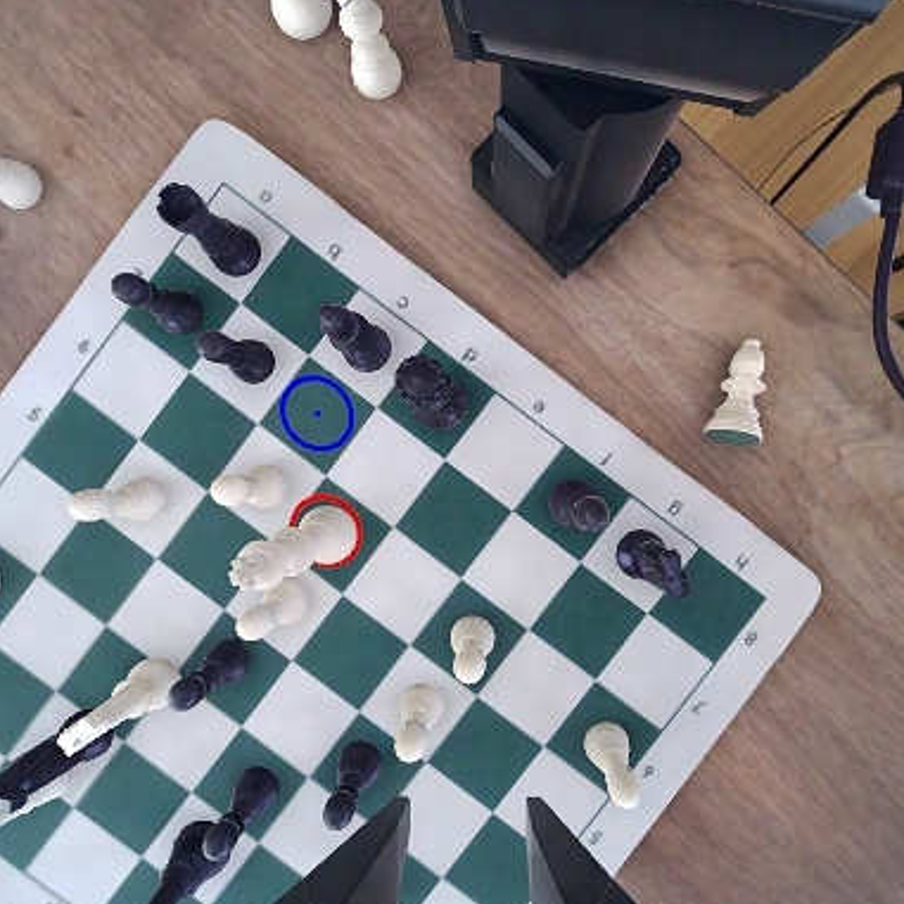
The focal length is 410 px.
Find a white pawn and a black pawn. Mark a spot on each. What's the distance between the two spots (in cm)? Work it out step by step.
White pawn: pixel (414, 731), depth: about 16.0 cm
Black pawn: pixel (236, 658), depth: about 18.1 cm
Difference across the image: about 8.5 cm
Depth difference = 18.1 - 16.0 = 2.1 cm
Total distance = sqrt(difference across the image^2 + depth difference^2) = sqrt(8.5^2 + 2.1^2) = 8.8 cm
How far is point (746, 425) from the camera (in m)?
0.166
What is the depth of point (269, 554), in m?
0.130
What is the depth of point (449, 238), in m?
0.187
